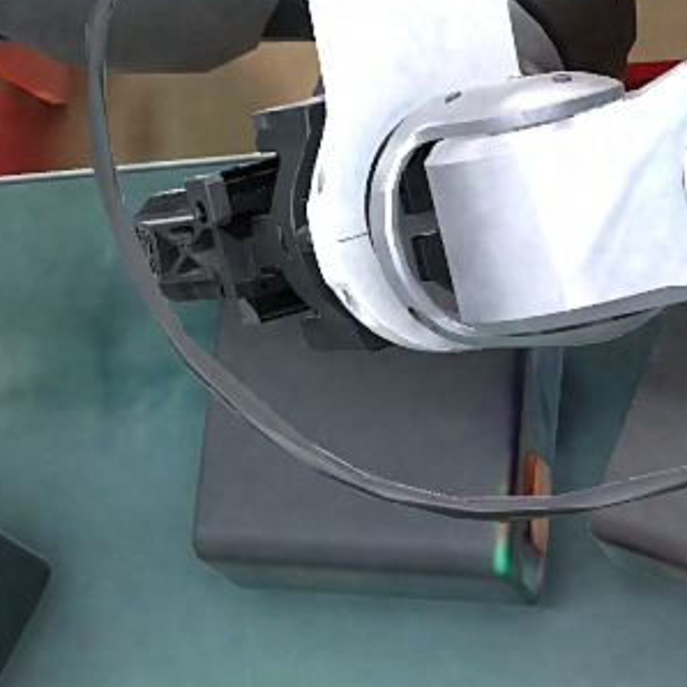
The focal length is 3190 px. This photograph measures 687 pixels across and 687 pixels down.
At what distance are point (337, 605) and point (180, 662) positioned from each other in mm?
51

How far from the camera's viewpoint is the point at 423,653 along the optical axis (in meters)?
0.940

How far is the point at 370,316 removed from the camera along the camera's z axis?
749 mm

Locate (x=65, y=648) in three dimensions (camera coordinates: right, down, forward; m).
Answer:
(-0.084, 0.093, 0.967)

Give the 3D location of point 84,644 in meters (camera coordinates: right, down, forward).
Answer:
(-0.079, 0.091, 0.966)

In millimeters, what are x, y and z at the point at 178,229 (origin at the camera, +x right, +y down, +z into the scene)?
(-42, -29, 808)

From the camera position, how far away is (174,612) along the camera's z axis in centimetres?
96.2

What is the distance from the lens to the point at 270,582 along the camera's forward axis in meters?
0.933

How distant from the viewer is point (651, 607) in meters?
0.927

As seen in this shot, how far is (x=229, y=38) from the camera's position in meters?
1.079

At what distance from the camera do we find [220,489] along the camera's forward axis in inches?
35.75

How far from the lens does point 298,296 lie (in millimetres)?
781

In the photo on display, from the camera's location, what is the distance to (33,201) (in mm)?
1009
